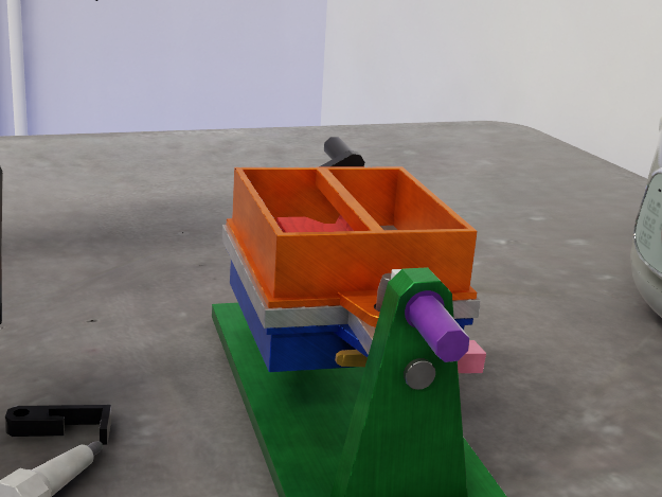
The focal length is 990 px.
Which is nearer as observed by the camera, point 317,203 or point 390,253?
point 390,253

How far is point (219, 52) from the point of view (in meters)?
1.810

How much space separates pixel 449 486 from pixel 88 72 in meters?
1.423

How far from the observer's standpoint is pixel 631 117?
107.9cm

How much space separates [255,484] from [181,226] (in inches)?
15.00

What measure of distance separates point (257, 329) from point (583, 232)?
1.488 feet

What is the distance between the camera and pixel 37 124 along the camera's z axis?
5.686ft

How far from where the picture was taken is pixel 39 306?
669 mm

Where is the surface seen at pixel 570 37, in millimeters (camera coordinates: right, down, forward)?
(284, -250, 1170)

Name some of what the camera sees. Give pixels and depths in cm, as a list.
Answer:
- stand (398, 458): 44.6 cm
- black hooked bar (47, 420): 51.6 cm
- cope (256, 198): 51.4 cm
- lock pin (444, 330): 39.0 cm

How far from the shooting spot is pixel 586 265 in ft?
2.628

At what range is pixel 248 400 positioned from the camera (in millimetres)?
545

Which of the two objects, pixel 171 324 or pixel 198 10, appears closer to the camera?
pixel 171 324

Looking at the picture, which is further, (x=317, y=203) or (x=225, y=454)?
(x=317, y=203)

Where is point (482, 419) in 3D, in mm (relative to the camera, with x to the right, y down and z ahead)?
(86, 97, 561)

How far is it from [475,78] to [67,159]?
619 mm

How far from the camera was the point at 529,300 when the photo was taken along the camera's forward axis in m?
0.726

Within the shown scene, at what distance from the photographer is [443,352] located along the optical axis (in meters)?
0.391
